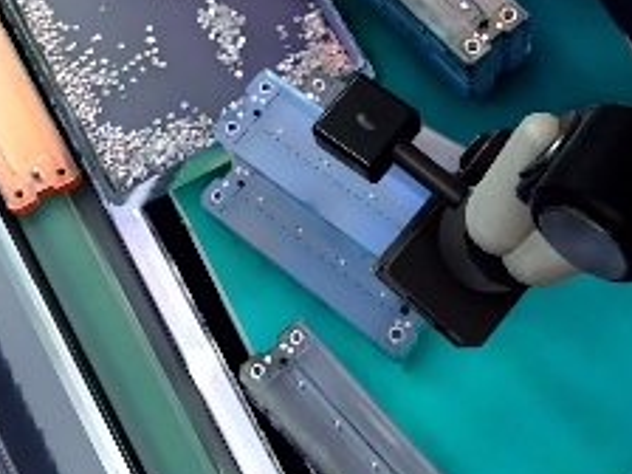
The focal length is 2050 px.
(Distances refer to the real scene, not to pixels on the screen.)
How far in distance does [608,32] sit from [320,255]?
249mm

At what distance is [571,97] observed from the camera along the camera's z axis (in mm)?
1351

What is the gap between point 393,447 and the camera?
1235mm

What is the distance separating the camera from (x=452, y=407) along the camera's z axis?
1.292 meters

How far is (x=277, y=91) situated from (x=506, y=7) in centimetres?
18.8

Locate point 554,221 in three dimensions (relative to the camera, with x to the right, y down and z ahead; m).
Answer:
(0.106, -0.007, 0.909)

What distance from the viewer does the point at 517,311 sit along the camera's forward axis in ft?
4.291

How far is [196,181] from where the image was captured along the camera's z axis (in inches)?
53.39

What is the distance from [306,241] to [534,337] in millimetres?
157

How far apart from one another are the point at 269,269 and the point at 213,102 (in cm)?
12.1

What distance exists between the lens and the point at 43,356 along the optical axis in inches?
60.72

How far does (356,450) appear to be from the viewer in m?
1.235

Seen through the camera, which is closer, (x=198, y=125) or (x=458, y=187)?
(x=458, y=187)

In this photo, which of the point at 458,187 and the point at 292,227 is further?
the point at 292,227

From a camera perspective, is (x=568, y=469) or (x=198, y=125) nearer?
(x=568, y=469)

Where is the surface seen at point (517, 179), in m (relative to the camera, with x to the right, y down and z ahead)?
(0.096, -0.028, 0.981)

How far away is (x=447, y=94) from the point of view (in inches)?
53.54

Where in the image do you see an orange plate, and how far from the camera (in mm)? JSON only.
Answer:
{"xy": [32, 167], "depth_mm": 1361}
